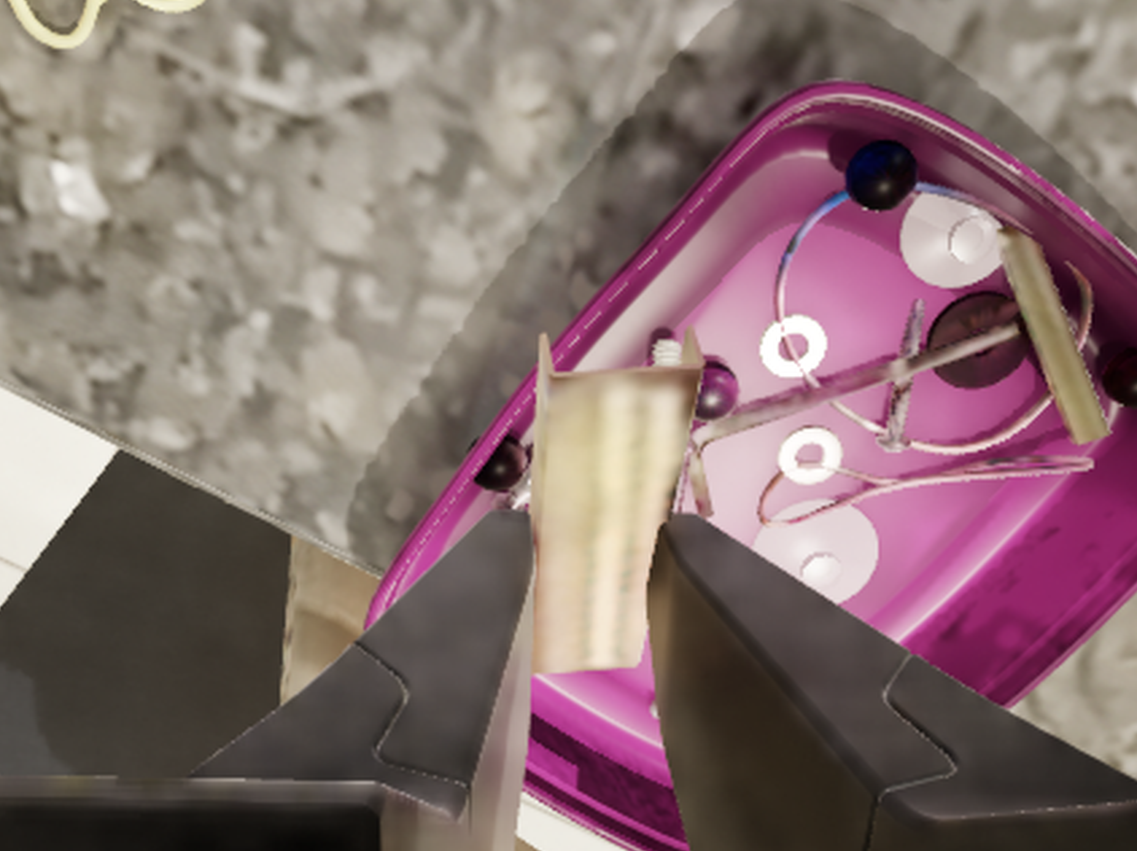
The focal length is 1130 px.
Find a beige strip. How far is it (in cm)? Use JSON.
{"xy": [583, 526], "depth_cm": 10.3}
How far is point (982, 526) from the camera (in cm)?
26.6
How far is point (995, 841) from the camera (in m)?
0.048
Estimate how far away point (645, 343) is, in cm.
25.0
